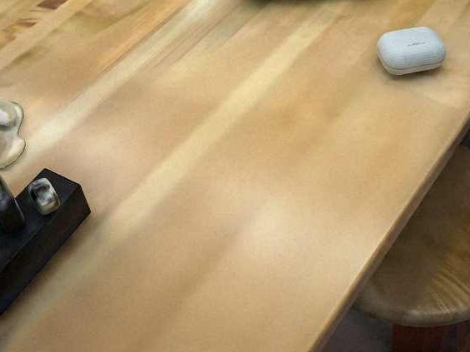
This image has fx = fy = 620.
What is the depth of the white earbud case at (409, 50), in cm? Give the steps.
Real size ≈ 6.2 cm
Endpoints: (378, 56), (444, 44)
Size in pixels = √((444 − 378)² + (56 − 44)²) = 67 px
Distance from the camera = focal length × real size ÷ size in pixels = 620 × 6.2 ÷ 67 = 57.4 cm
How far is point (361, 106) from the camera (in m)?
0.598
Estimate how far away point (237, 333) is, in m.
0.461
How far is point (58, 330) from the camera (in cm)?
47.6
